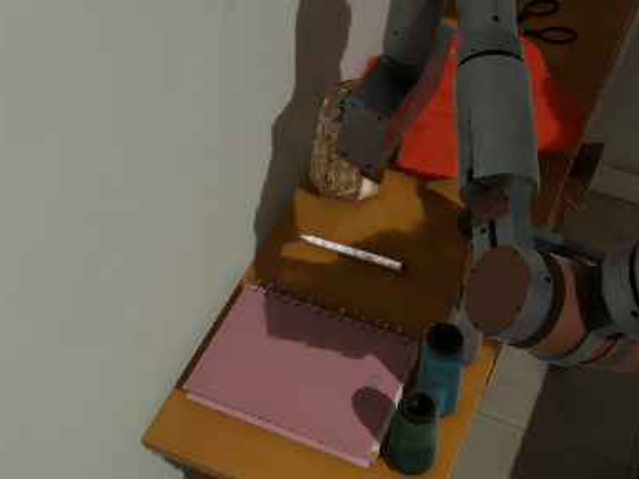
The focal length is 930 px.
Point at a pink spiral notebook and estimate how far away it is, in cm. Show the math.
Location: (350, 395)
Endpoints: (276, 432), (325, 306)
Size in the image = sqrt((325 - 276)^2 + (432 - 306)^2) = 135 px
Physical size: about 15.0 cm
Depth = focal length * physical size / size in the image = 930 * 15.0 / 135 = 103.3 cm
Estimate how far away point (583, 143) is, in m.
1.260
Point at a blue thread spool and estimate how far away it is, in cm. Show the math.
Location: (446, 370)
Endpoints: (419, 367), (460, 372)
Size in the image = sqrt((460 - 419)^2 + (372 - 367)^2) = 41 px
Physical size: about 3.9 cm
Depth = focal length * physical size / size in the image = 930 * 3.9 / 41 = 88.5 cm
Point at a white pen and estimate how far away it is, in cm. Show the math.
Location: (373, 258)
Endpoints: (301, 236), (400, 266)
Size in the image = sqrt((400 - 301)^2 + (266 - 236)^2) = 103 px
Physical size: about 12.5 cm
Depth = focal length * physical size / size in the image = 930 * 12.5 / 103 = 112.9 cm
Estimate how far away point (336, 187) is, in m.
1.117
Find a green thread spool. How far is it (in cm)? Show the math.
Location: (413, 441)
Endpoints: (391, 430), (437, 435)
Size in the image = sqrt((437 - 391)^2 + (435 - 430)^2) = 46 px
Physical size: about 4.3 cm
Depth = focal length * physical size / size in the image = 930 * 4.3 / 46 = 86.9 cm
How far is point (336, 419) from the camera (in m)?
0.925
